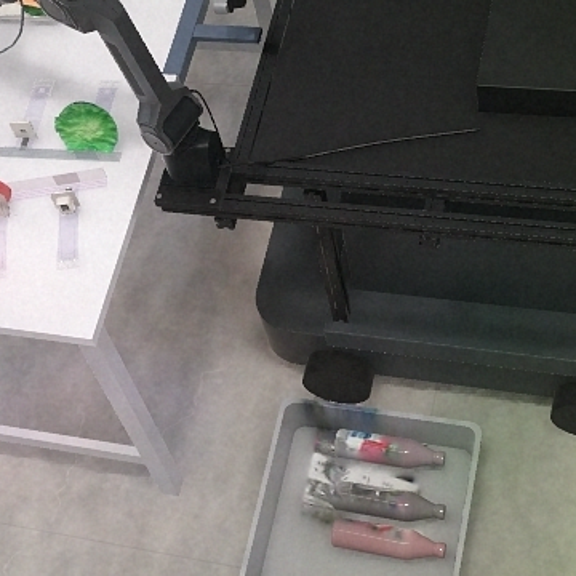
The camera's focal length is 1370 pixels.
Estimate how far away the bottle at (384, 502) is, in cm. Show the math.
Real span ~ 21.7 cm
Endpoints: (333, 494), (446, 512)
Apparent span = sqrt((446 - 333)**2 + (512 - 494)**2) = 114 px
Depth = focal length * real span / apparent span = 1370 * 21.7 / 114 = 260.8 cm
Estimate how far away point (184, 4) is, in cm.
252.7
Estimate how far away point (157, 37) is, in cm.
250.5
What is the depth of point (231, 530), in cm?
277.7
